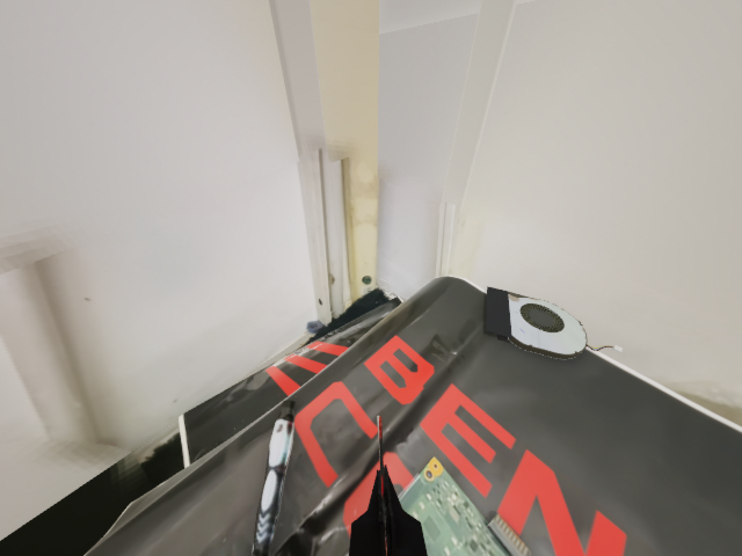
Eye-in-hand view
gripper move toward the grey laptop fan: right: 0.20 meters / up: 0.06 meters / forward: 0.13 meters
